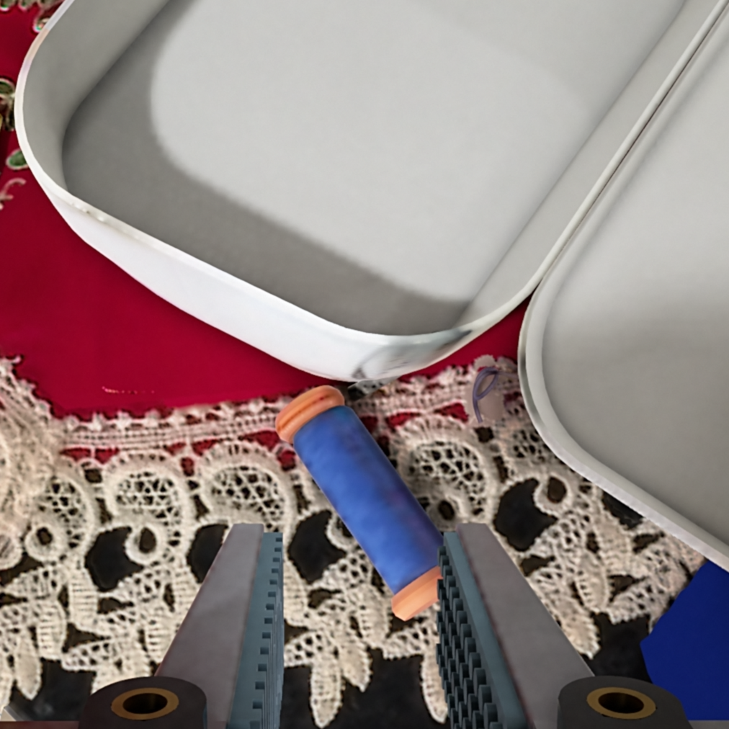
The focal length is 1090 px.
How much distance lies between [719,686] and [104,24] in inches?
8.89

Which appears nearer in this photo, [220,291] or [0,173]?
[220,291]

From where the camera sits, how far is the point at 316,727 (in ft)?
0.871

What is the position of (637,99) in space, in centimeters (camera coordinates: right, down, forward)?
(6.7, -6.5, 26.8)

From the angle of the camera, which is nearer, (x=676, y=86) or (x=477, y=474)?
(x=676, y=86)

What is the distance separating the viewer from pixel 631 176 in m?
0.254

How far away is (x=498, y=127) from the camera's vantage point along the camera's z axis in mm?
297

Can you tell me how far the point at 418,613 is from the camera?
0.264m

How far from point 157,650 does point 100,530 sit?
0.035 meters

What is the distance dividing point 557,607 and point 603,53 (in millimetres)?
149

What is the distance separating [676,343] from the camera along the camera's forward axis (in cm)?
22.4

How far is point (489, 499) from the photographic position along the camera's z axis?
10.82 inches

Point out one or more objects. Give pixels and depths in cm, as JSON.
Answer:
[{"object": "blue thread spool", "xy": [310, 431], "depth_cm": 26.5}]

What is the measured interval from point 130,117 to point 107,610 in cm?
13.8

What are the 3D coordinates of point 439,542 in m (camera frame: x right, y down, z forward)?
(0.018, 0.042, 0.259)

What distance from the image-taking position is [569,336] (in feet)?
0.787

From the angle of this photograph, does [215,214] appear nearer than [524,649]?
No

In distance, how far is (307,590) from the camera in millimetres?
273
